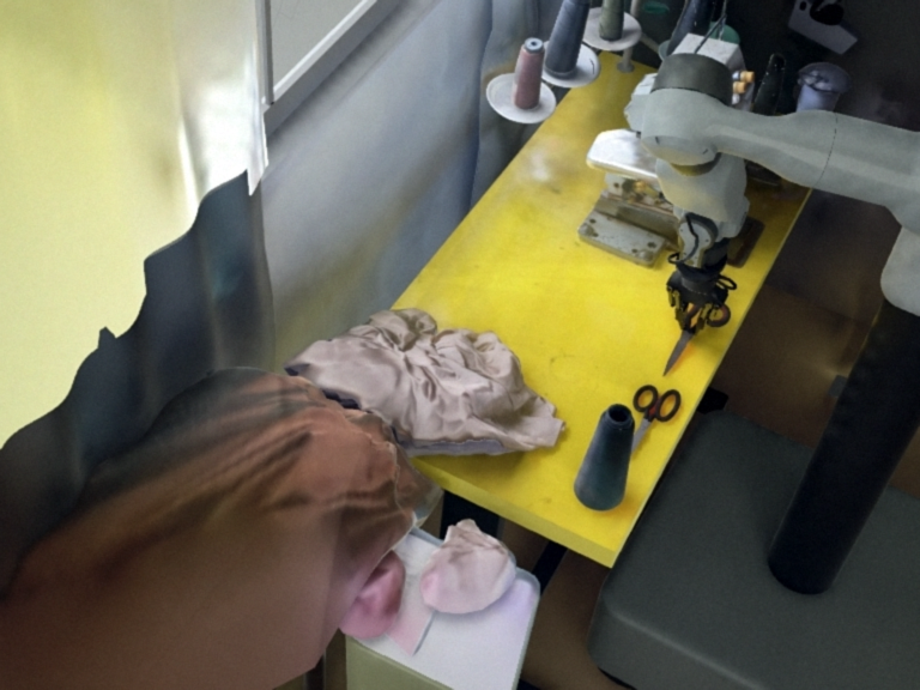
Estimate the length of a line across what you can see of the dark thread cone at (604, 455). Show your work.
Physical size ≈ 6.1 cm
Endpoints: (587, 449), (628, 465)
Size in the image = √((628 − 587)² + (465 − 449)²) = 44 px
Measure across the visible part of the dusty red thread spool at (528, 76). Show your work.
Physical size ≈ 12.9 cm
Endpoints: (523, 109), (534, 38)
Size in the image = √((534 − 523)² + (109 − 38)²) = 72 px
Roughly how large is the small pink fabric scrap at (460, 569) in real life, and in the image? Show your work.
Physical size ≈ 10.7 cm
Endpoints: (432, 551), (500, 595)
Size in the image = √((500 − 432)² + (595 − 551)²) = 81 px
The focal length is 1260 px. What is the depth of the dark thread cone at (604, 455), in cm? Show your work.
Depth = focal length × physical size / size in the image = 1260 × 6.1 / 44 = 174.7 cm
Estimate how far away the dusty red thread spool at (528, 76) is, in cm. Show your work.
Depth = focal length × physical size / size in the image = 1260 × 12.9 / 72 = 225.8 cm
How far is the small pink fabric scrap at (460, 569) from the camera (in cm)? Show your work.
Depth = focal length × physical size / size in the image = 1260 × 10.7 / 81 = 166.4 cm
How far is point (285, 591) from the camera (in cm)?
156.1
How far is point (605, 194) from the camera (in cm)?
215.9
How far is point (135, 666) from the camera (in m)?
1.485
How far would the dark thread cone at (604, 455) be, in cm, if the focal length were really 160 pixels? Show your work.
Depth = focal length × physical size / size in the image = 160 × 6.1 / 44 = 22.2 cm
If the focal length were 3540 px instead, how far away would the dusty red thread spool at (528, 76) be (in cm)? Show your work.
Depth = focal length × physical size / size in the image = 3540 × 12.9 / 72 = 634.2 cm
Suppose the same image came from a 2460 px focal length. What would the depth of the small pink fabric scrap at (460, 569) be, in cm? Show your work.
Depth = focal length × physical size / size in the image = 2460 × 10.7 / 81 = 325.0 cm
